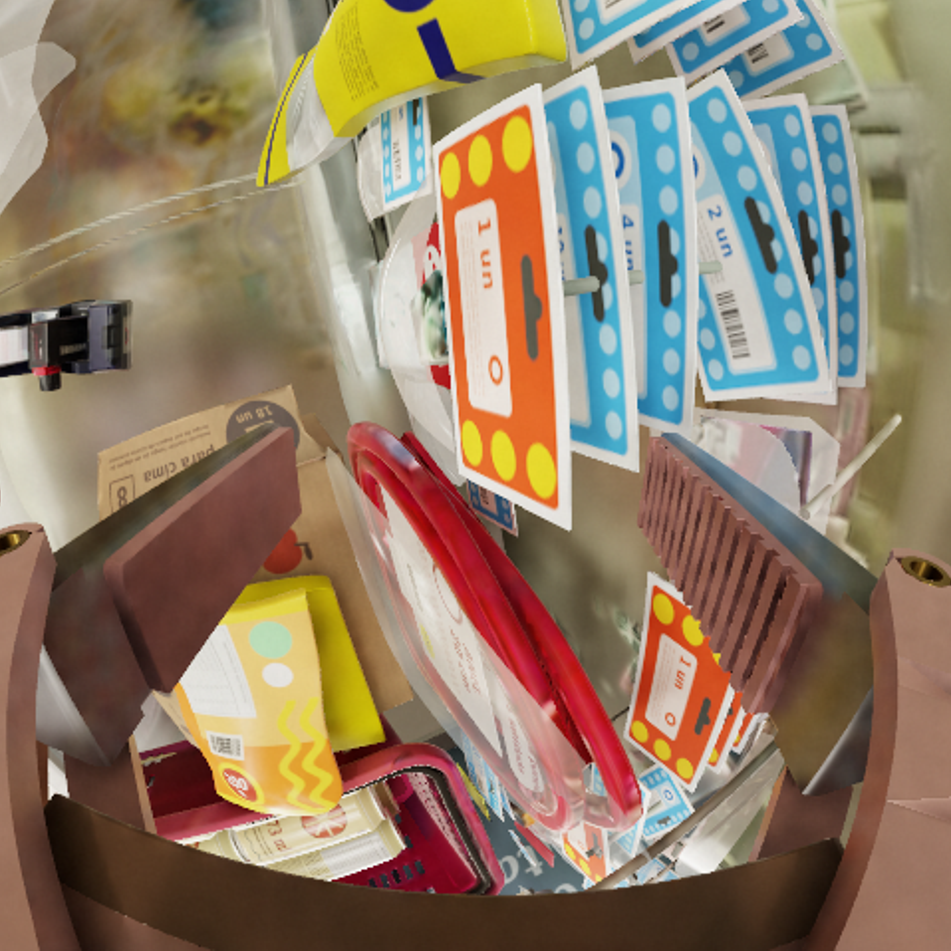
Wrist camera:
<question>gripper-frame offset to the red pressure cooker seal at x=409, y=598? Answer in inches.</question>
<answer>Left by 0.8in, down by 2.4in and forward by 1.4in</answer>
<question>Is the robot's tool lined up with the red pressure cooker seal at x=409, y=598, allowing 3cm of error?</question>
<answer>No</answer>
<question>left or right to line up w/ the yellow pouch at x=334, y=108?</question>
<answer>Left</answer>
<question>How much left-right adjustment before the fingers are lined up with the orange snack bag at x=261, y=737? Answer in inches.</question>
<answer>Left by 5.2in</answer>
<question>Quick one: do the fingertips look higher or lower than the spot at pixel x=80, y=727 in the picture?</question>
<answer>Higher</answer>
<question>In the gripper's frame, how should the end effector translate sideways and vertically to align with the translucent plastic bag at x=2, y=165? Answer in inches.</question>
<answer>Left by 10.2in and up by 5.7in</answer>
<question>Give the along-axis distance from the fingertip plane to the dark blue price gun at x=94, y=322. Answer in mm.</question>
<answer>146mm</answer>
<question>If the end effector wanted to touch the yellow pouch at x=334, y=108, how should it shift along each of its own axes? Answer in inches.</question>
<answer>Left by 2.0in, up by 4.4in and forward by 3.0in</answer>
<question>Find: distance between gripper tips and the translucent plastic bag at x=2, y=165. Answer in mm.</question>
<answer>308mm</answer>
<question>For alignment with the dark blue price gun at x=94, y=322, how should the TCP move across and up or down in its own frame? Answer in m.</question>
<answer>Left by 0.238m and up by 0.041m</answer>
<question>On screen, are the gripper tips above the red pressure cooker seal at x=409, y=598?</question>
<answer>Yes</answer>
